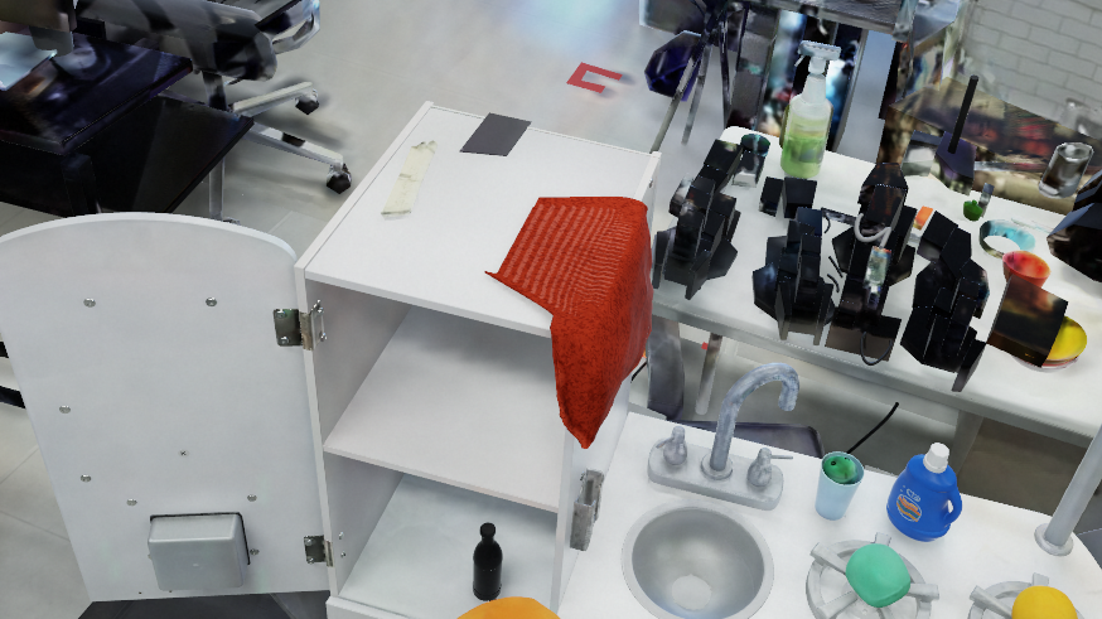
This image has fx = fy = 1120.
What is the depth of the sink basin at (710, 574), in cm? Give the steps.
True size: about 16.5 cm
Opposite edges: (621, 559), (772, 559)
Size in pixels = 772 - 621 = 151 px
Distance = focal length * true size / size in pixels = 1120 * 16.5 / 151 = 122.4 cm
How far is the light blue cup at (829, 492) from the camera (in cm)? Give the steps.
True size: about 7.6 cm
Opposite edges: (819, 514), (849, 455)
Size in pixels = sqrt((849 - 819)^2 + (514 - 455)^2) = 66 px
Distance = focal length * true size / size in pixels = 1120 * 7.6 / 66 = 129.0 cm
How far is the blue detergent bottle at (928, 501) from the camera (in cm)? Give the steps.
True size: about 7.4 cm
Opposite edges: (896, 479), (955, 520)
Size in pixels = sqrt((955 - 896)^2 + (520 - 479)^2) = 72 px
Distance = focal length * true size / size in pixels = 1120 * 7.4 / 72 = 115.1 cm
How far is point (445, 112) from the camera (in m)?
1.163
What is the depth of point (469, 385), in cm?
116.6
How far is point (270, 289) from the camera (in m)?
0.969
